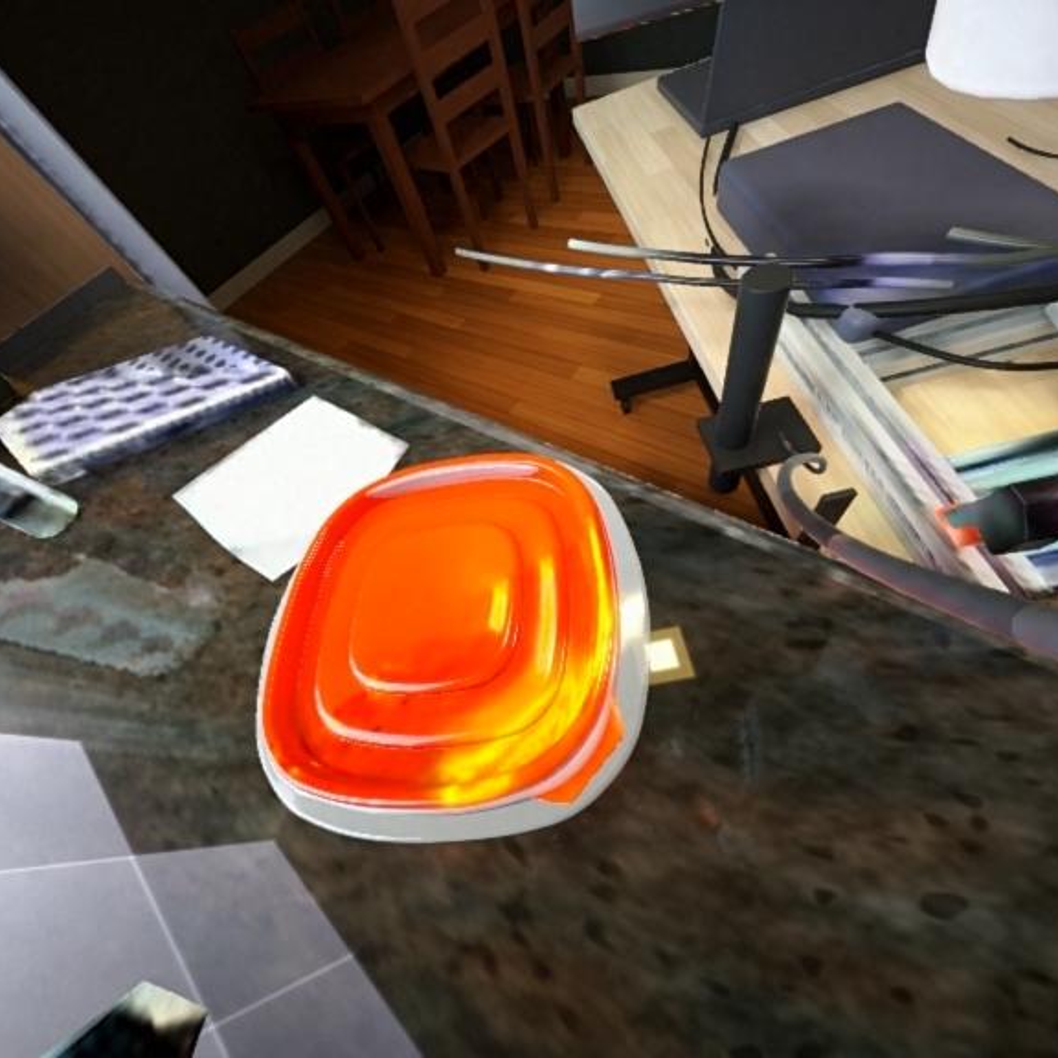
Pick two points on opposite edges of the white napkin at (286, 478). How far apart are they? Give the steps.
Real size: about 15.7 cm
Opposite edges: (222, 543), (350, 415)
Size in pixels = sqrt((350 - 222)^2 + (543 - 415)^2) = 181 px
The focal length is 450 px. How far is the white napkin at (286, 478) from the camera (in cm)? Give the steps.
Depth = focal length * real size / size in pixels = 450 * 15.7 / 181 = 39.0 cm
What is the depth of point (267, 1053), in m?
0.203
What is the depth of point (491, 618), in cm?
18.1
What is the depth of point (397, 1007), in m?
0.200
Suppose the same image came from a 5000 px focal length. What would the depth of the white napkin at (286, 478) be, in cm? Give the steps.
Depth = focal length * real size / size in pixels = 5000 * 15.7 / 181 = 433.7 cm
